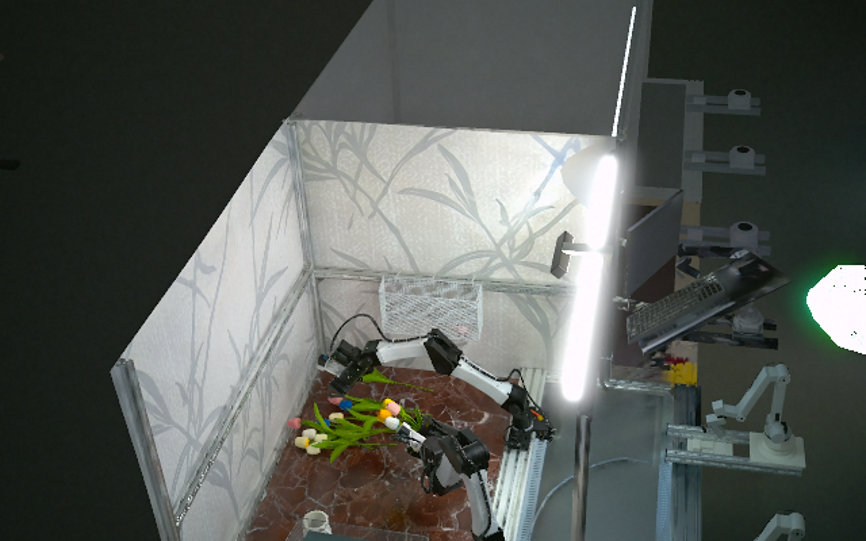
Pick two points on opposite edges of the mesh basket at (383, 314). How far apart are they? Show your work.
Actual span ≈ 36.1 cm
Opposite edges: (380, 305), (483, 309)
Apparent span = √((483 - 380)² + (309 - 305)²) = 103 px
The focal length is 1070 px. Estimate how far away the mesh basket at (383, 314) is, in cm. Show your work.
Distance from the camera = focal length · actual span / apparent span = 1070 · 36.1 / 103 = 375.0 cm
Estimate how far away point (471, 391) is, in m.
3.670
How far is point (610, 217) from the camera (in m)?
2.849
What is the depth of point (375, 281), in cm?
364.1
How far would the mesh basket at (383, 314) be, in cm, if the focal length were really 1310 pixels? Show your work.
Distance from the camera = focal length · actual span / apparent span = 1310 · 36.1 / 103 = 459.1 cm
